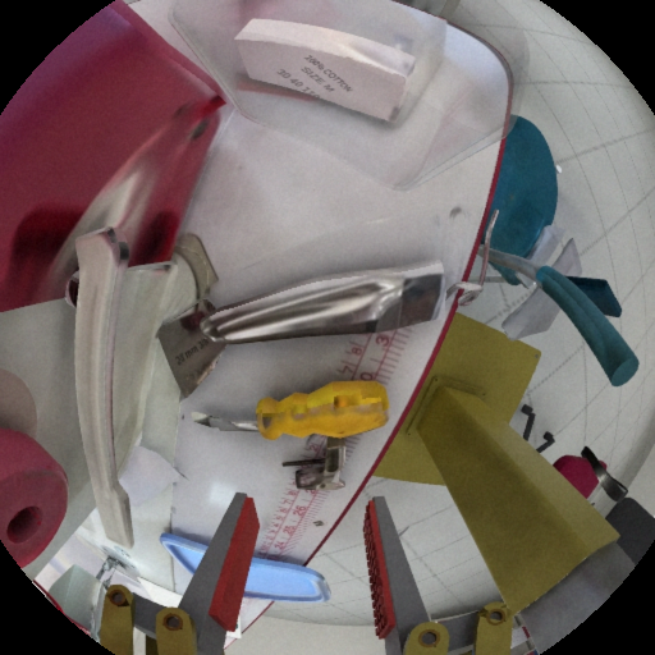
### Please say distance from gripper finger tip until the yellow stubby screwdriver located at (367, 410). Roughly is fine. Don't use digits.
two inches

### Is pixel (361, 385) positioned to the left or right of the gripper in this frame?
right

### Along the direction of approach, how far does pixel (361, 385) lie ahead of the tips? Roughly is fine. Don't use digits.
one inch

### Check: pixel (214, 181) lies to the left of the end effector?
yes

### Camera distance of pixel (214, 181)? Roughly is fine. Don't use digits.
four inches

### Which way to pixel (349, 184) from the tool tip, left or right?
right

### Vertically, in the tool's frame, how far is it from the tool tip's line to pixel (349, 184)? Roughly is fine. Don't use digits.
up six inches

